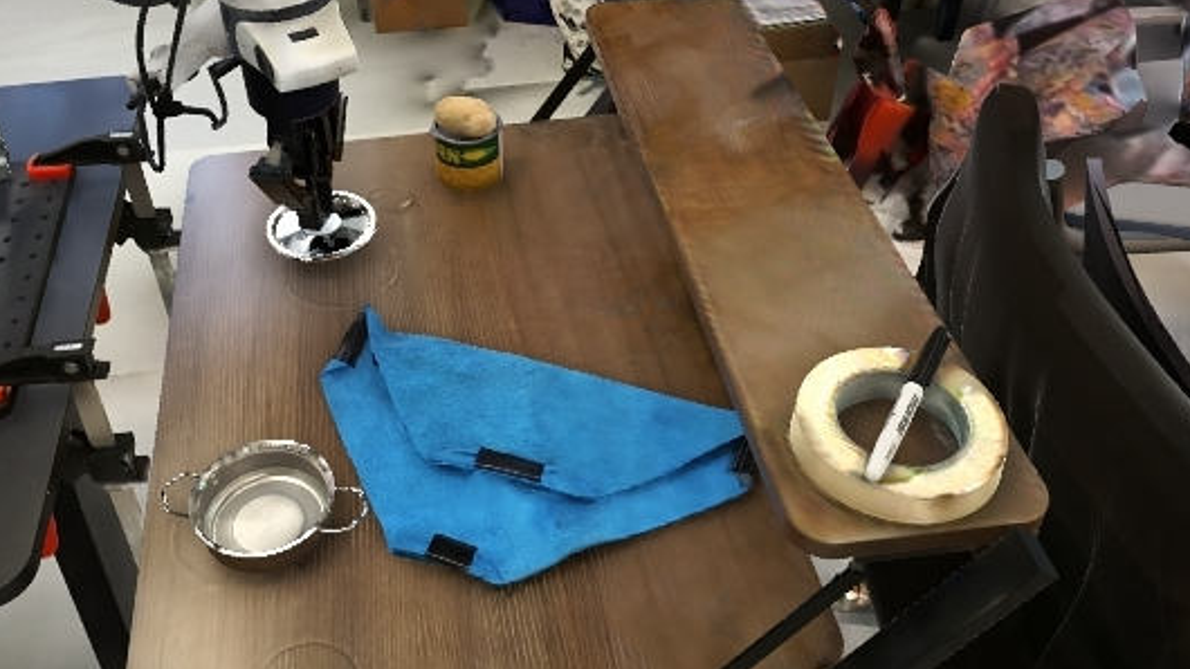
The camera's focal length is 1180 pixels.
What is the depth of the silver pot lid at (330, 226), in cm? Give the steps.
Actual span ≈ 9.7 cm
Edges: (269, 244), (375, 213)
Span in the image = sqrt((375 - 269)^2 + (244 - 213)^2) = 110 px
Distance from the camera = focal length * actual span / span in the image = 1180 * 9.7 / 110 = 104.1 cm
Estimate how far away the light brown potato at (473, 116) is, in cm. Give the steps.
Actual span ≈ 5.6 cm
Edges: (436, 116), (495, 116)
Span in the image = 495 - 436 = 59 px
Distance from the camera = focal length * actual span / span in the image = 1180 * 5.6 / 59 = 112.0 cm
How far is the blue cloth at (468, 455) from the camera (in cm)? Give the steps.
Actual span ≈ 27.0 cm
Edges: (332, 415), (683, 518)
Span in the image = sqrt((683 - 332)^2 + (518 - 415)^2) = 366 px
Distance from the camera = focal length * actual span / span in the image = 1180 * 27.0 / 366 = 87.0 cm
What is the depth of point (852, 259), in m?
0.819
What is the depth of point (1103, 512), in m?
0.795
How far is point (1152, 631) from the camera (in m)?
0.762
